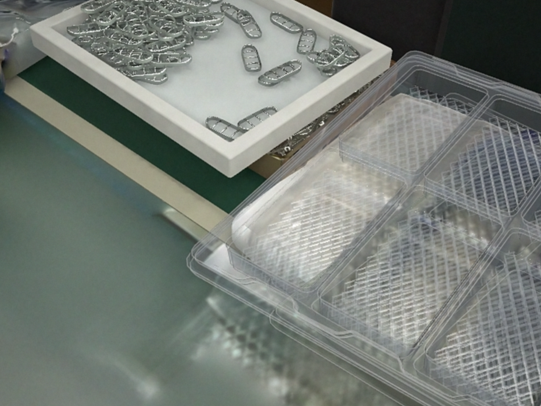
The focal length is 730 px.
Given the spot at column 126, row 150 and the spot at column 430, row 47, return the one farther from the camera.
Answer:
Of the spot at column 126, row 150 and the spot at column 430, row 47, the one with the larger depth is the spot at column 430, row 47.
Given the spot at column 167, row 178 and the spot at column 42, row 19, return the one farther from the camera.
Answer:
Of the spot at column 167, row 178 and the spot at column 42, row 19, the one with the larger depth is the spot at column 42, row 19.
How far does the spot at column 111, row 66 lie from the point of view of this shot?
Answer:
In this image, the depth of the spot at column 111, row 66 is roughly 88.2 centimeters.
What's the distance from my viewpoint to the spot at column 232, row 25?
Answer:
From where the picture was taken, the spot at column 232, row 25 is about 97.4 centimeters away.
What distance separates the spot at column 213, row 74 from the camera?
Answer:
The spot at column 213, row 74 is at a depth of 89.6 centimeters.
